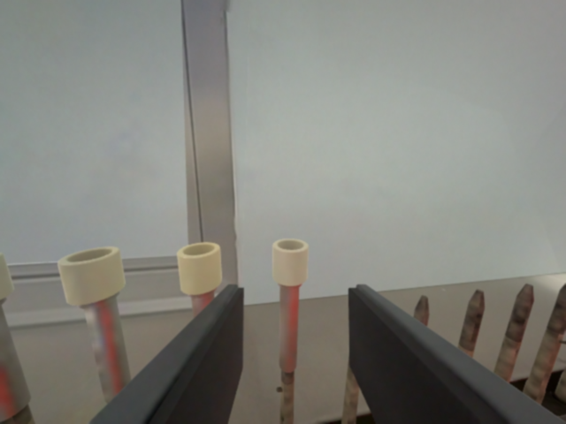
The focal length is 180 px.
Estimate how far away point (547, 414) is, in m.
0.022
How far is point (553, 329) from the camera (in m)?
0.167
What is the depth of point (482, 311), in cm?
14.0
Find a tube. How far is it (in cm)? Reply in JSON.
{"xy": [289, 283], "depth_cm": 10.0}
